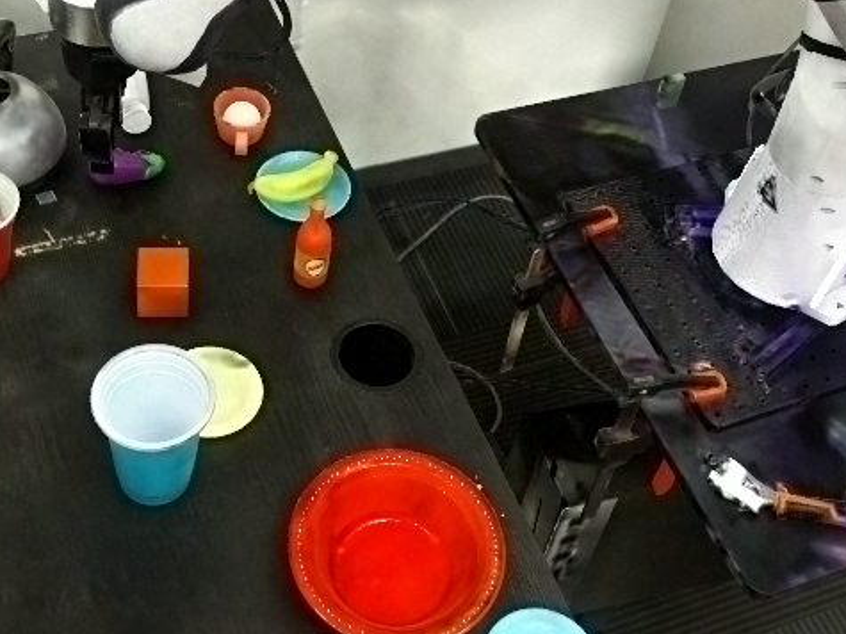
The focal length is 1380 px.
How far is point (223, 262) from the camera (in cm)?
136.6
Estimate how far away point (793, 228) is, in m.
1.280
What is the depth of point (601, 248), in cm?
141.1
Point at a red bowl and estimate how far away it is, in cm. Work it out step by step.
Location: (423, 545)
Endpoints: (288, 549), (505, 549)
Apparent span = 505 - 288 = 217 px
Physical span ≈ 17.8 cm
Depth = focal length · physical span / apparent span = 1380 · 17.8 / 217 = 113.2 cm
